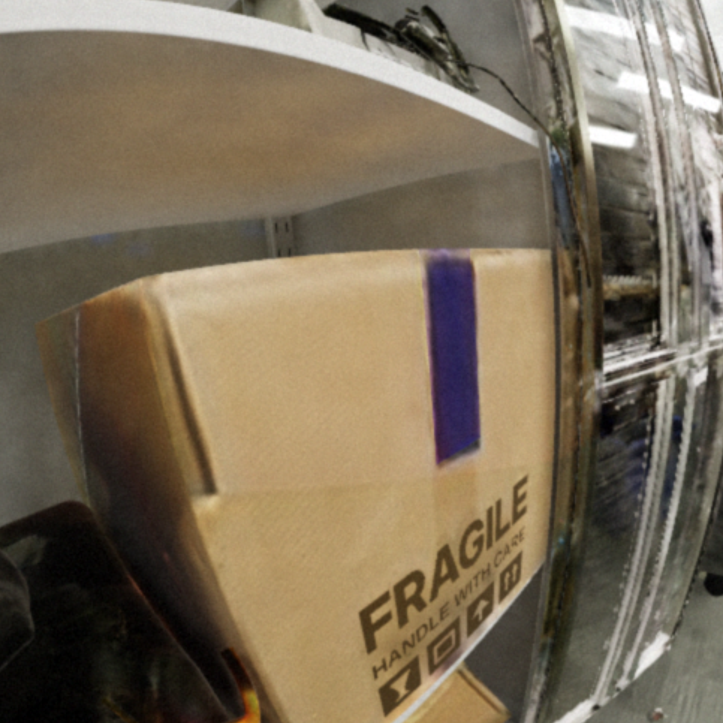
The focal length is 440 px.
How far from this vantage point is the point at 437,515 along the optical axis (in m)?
0.252

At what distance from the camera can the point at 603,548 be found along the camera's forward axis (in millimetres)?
423

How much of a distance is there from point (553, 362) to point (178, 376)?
312 mm

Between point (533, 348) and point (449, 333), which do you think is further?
point (533, 348)

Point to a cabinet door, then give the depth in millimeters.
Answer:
(656,395), 414 millimeters

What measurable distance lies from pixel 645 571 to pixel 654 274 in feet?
1.303

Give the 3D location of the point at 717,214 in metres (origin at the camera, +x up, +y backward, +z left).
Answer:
(0.215, -0.438, -0.476)

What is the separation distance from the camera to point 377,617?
0.726 feet

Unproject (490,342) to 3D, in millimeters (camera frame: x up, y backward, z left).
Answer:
(13, -278, -83)

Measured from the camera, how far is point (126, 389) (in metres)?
0.165

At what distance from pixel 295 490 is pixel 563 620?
0.423 meters

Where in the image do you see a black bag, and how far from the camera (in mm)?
(63, 722), 109 mm

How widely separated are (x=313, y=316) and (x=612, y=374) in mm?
305

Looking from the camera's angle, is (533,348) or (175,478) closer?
(175,478)

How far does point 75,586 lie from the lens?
20.0cm

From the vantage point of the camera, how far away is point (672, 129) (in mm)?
358

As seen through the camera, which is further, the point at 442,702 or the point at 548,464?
the point at 442,702

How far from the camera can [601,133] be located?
33.0 cm

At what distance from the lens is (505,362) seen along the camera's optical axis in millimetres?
294
